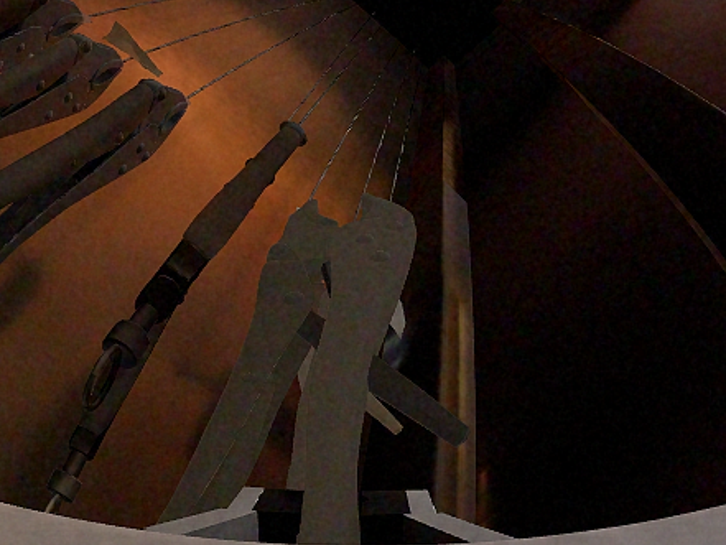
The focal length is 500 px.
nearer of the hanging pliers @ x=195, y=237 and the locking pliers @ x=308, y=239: The hanging pliers
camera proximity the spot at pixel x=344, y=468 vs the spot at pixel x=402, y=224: The spot at pixel x=344, y=468
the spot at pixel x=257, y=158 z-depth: 9 inches
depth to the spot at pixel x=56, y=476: 7 inches
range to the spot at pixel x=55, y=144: 7 inches
